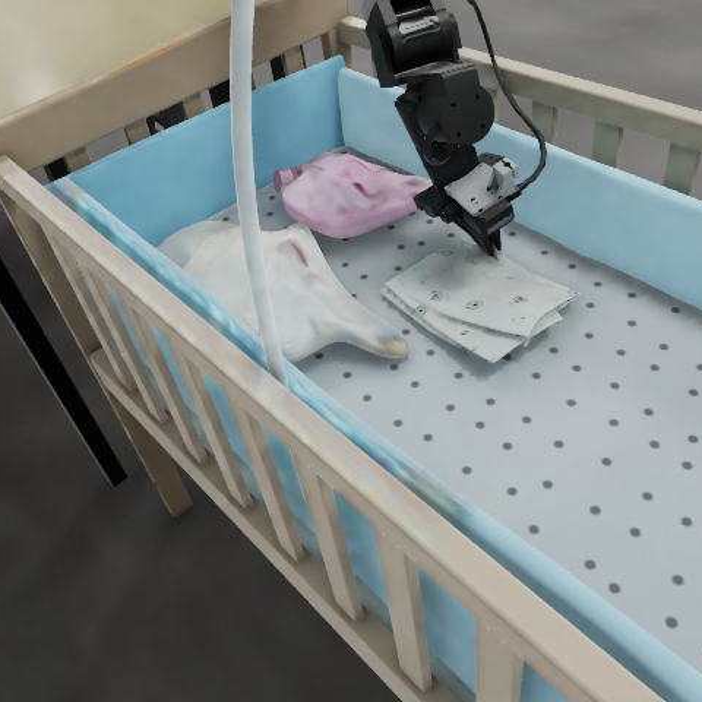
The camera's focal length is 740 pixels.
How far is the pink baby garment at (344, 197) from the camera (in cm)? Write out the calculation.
True size: about 18.4 cm
Endpoints: (273, 174), (404, 216)
Size in the image = sqrt((404 - 273)^2 + (216 - 174)^2) = 138 px
Depth = focal length * true size / size in the image = 740 * 18.4 / 138 = 98.7 cm
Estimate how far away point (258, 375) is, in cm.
54.2
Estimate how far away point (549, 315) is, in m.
0.77
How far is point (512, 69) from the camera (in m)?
0.86
